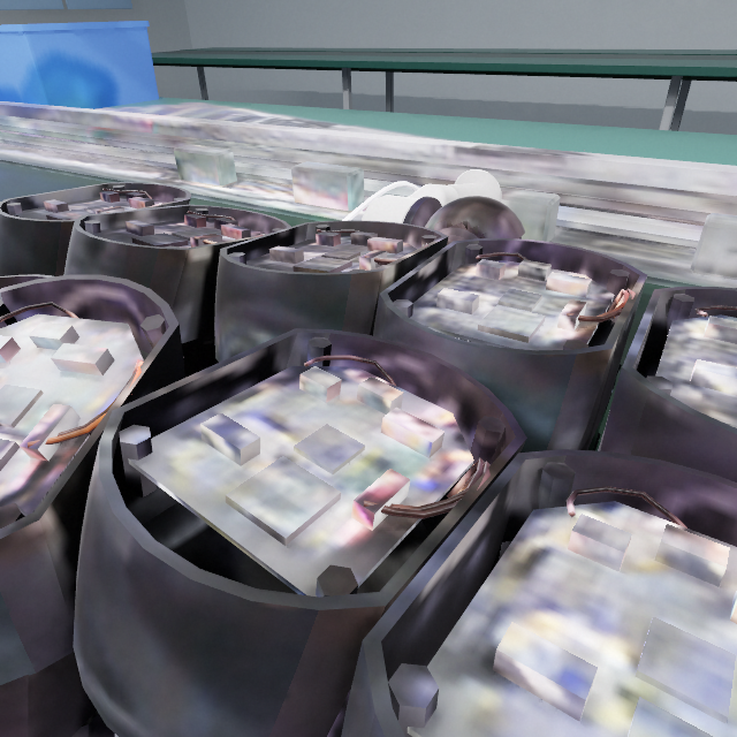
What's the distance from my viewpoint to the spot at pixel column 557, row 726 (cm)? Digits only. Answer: 6.4
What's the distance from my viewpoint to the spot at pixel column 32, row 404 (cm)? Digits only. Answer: 12.1
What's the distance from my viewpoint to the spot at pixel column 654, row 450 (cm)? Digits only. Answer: 11.2
